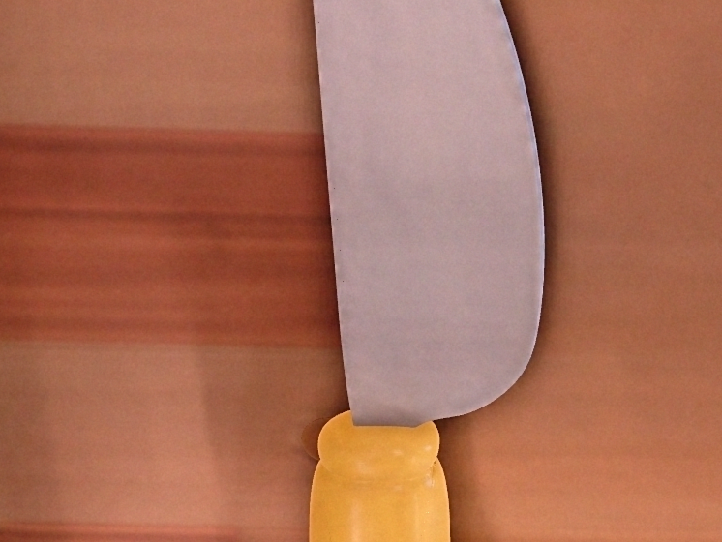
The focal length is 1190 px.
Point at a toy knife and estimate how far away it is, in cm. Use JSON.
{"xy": [408, 305], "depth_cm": 14.0}
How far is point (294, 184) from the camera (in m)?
0.141
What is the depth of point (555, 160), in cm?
14.0
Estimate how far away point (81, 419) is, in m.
0.157
